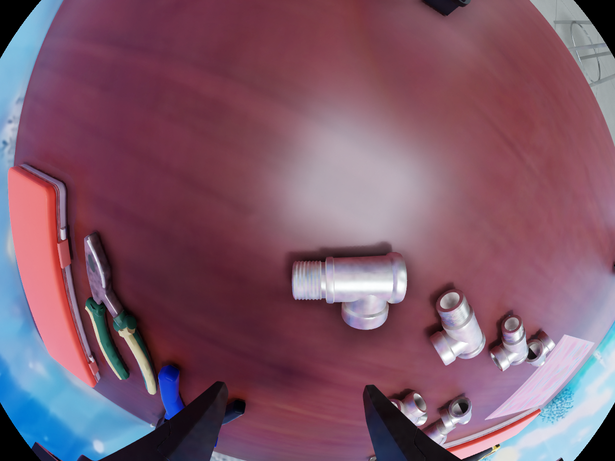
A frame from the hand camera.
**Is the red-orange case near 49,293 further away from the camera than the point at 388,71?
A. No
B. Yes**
B.

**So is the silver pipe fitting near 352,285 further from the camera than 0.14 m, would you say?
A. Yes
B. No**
B.

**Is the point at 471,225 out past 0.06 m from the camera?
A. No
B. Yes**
B.

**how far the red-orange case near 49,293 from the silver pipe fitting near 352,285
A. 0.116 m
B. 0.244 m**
B.

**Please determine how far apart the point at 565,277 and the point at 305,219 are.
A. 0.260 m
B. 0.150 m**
A.

